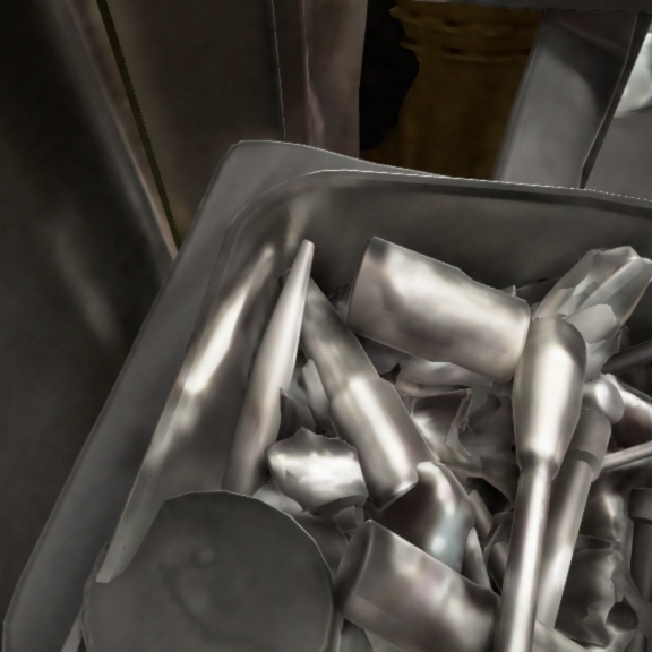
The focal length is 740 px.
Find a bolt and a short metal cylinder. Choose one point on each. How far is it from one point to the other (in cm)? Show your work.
Bolt: at (646, 559), depth ≈ 15.0 cm
Short metal cylinder: at (438, 322), depth ≈ 15.1 cm
Gap in the image plane ≈ 6.4 cm
Depth gap = 15.1 − 15.0 = 0.1 cm
Straight-line distance = √(gap in the image plane² + depth gap²) = √(6.4² + 0.1²) = 6.4 cm
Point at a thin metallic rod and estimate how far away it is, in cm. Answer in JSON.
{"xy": [651, 449], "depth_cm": 15.0}
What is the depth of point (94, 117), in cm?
26.9
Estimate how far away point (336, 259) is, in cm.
18.3
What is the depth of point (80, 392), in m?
0.320
